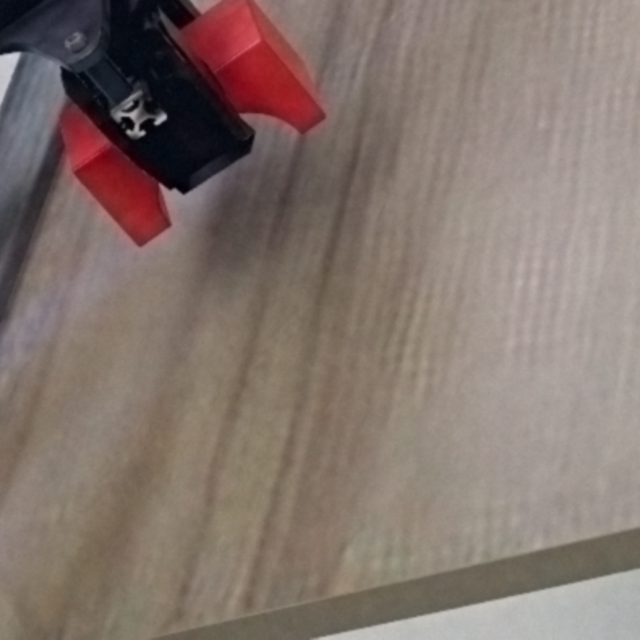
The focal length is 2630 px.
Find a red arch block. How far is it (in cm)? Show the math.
Position in the image: (240, 51)
Edge pixels: (213, 6), (303, 132)
Size in the image = sqrt((303 - 213)^2 + (132 - 6)^2) = 155 px
Real size ≈ 4.1 cm
Distance from the camera = focal length * real size / size in the image = 2630 * 4.1 / 155 = 69.6 cm
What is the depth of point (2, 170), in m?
0.828
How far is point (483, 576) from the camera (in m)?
0.574
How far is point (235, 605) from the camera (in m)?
0.609
